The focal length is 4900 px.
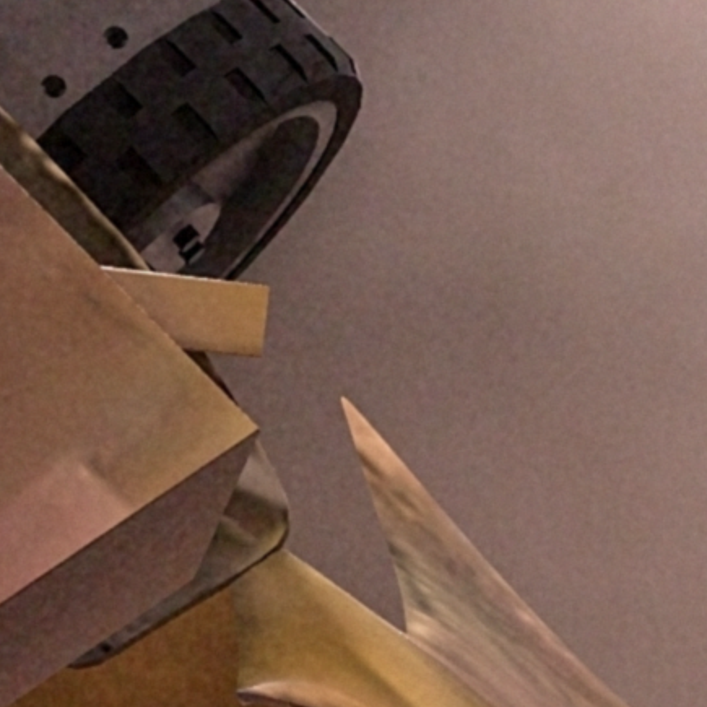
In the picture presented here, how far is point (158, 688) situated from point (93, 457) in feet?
0.918

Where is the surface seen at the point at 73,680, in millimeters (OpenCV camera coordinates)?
(-67, 78, 1169)

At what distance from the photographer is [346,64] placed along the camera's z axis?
164.4 centimetres

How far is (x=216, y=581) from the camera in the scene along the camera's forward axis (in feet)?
3.567

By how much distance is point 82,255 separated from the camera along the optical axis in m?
0.913

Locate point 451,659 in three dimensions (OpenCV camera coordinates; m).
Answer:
(0.022, 0.070, 1.132)

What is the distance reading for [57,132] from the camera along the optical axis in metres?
1.574

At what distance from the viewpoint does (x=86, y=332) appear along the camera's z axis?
907 mm

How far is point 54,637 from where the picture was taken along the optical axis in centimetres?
93.8

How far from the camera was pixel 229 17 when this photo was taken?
160.7 cm

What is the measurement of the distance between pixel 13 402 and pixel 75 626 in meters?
0.063

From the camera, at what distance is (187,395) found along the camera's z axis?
905 mm

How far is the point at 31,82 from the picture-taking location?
64.02 inches

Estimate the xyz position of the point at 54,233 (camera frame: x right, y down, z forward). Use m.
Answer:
(-0.056, -0.022, 0.914)

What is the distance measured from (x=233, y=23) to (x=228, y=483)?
69.2 cm

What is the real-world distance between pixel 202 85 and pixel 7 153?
0.447 metres

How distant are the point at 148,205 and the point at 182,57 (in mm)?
53
